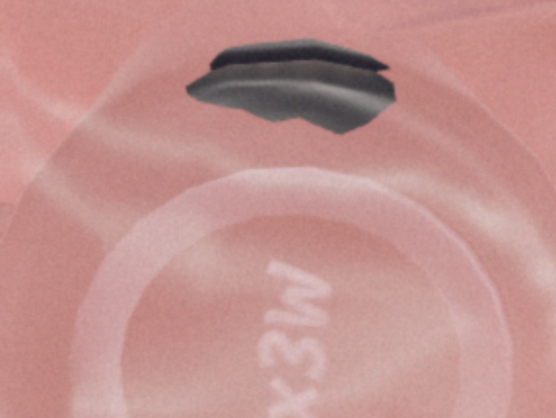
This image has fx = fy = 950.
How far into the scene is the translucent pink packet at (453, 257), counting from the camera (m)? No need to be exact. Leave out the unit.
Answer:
0.11
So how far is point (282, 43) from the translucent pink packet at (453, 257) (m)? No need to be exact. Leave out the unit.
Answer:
0.03
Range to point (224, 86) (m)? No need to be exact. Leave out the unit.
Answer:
0.11
